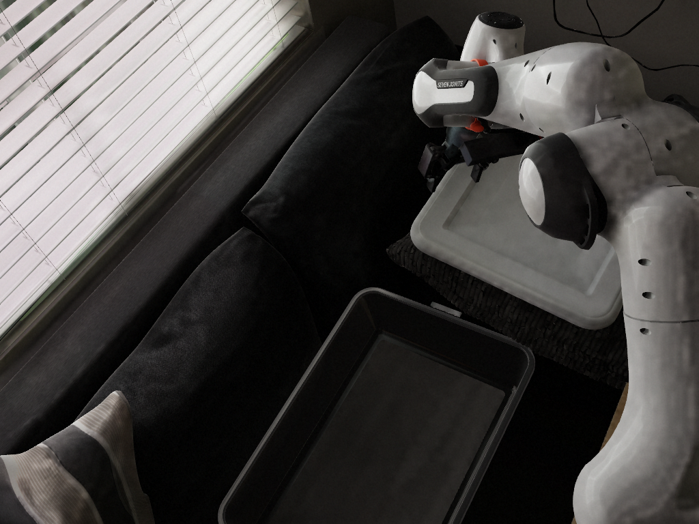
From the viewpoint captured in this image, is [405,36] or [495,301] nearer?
[495,301]

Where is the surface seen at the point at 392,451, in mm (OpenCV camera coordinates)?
(86, 383, 1507)

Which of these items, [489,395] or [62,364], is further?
[489,395]

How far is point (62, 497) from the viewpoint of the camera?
1043mm

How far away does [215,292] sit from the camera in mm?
1398

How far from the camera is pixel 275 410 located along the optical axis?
1.476 meters

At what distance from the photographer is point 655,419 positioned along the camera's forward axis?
26.68 inches

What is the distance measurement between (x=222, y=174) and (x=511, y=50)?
70.1 centimetres

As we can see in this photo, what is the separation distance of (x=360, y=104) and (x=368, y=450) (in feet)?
2.352

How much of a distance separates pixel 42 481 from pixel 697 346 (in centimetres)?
87.6

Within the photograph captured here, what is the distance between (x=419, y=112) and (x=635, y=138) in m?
0.431

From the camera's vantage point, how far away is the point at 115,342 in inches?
53.62

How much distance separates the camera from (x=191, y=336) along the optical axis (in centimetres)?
135.6

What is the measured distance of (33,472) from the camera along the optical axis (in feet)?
3.500

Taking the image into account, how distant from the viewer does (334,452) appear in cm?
152.6

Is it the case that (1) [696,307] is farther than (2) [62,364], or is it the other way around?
(2) [62,364]

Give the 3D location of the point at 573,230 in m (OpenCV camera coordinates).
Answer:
(0.215, -0.031, 0.717)
